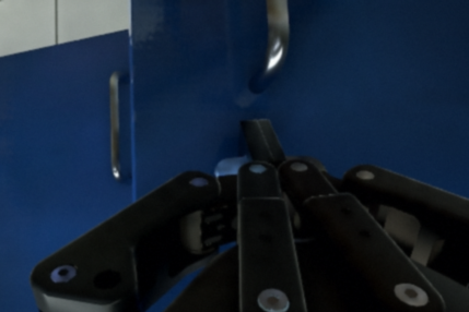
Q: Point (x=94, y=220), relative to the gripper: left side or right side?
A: Looks like left.
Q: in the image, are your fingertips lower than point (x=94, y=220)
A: No.
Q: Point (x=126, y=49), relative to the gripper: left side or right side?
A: Looks like left.
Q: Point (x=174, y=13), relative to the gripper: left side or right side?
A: Looks like left.
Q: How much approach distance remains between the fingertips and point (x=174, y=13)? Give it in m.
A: 0.037 m along the approach axis.
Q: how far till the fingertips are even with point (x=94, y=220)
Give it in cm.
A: About 19.3 cm, forward only.
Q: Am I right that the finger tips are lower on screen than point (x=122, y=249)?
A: No.
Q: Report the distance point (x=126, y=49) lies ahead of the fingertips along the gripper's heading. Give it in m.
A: Something like 0.292 m.
